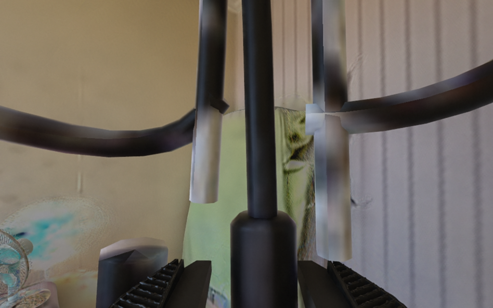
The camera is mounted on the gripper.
How far ahead of the fingertips is point (203, 50), measured along the gripper's pointing direction? Give it in inches.
Answer: 0.4 inches
Robot, how far forward along the gripper's axis is point (213, 10) from your fingertips? Give it in inches.
Answer: 0.5 inches
How far off is point (220, 42) from the hand's fingertips?
1) 5.1 inches
2) 1.6 inches
3) 9.0 inches
4) 2.8 inches
Answer: 1) 5.1 inches
Give me the side offset to point (203, 50), measured from the fingertips.
1) left by 1.1 inches
2) right by 1.1 inches
Answer: 1) left by 1.1 inches
Please report the left/right offset of point (213, 10) from the gripper.
1) left by 0.9 inches
2) right by 0.9 inches
Answer: 1) left by 0.9 inches
What vertical offset, in the gripper frame, lies between point (203, 50) and the gripper's approach axis?
1) up by 4.8 inches
2) down by 4.8 inches
Answer: 1) up by 4.8 inches
How big a vertical shift, in the gripper's frame, aims the gripper at point (213, 10)?
1) down by 5.6 inches
2) up by 5.6 inches
Answer: 2) up by 5.6 inches
